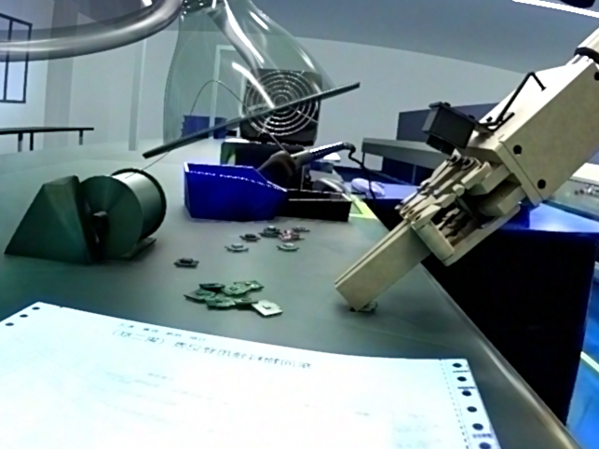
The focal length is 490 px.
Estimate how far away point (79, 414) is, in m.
0.160
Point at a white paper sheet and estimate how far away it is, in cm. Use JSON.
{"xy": [293, 437], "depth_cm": 16.2}
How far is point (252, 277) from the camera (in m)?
0.345
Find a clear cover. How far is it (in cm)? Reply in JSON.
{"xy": [211, 86], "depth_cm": 31.2}
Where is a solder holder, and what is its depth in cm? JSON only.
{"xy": [57, 224], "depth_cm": 32.3}
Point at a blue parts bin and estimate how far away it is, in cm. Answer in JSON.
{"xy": [230, 183], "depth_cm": 52.1}
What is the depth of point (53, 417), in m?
0.156
